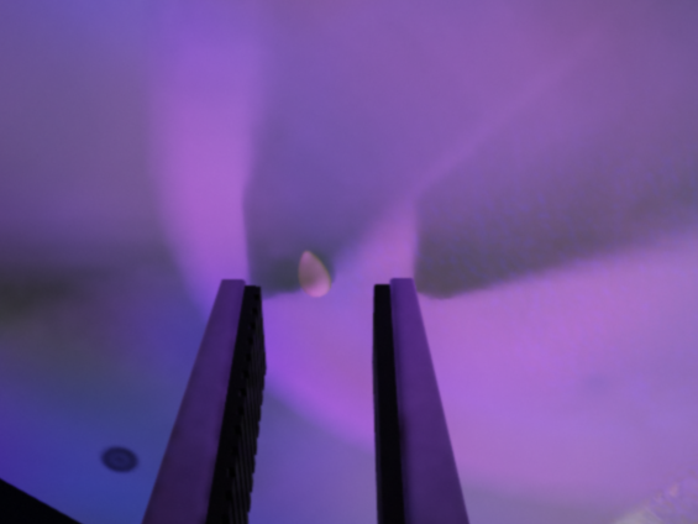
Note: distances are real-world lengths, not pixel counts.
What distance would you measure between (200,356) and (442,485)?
0.047 m

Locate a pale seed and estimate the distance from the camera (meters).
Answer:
(314,286), 0.184 meters

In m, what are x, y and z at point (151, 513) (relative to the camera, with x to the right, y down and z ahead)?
(-0.027, 0.034, 0.120)

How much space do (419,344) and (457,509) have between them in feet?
0.115

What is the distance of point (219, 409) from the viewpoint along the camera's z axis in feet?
0.450

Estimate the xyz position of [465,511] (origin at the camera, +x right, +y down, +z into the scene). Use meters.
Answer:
(0.016, 0.034, 0.121)

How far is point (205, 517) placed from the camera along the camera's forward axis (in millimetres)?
121

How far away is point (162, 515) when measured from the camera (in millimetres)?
120

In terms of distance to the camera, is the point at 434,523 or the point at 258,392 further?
the point at 258,392

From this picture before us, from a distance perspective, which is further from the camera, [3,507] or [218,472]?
[3,507]

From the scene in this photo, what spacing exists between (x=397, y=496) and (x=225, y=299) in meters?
0.053

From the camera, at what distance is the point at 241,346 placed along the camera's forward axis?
0.150 metres

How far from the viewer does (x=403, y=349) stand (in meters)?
0.148

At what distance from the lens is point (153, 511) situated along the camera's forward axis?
0.121 metres

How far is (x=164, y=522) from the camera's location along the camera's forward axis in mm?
119

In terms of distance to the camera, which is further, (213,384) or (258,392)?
(258,392)

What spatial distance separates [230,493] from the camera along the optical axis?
125 mm
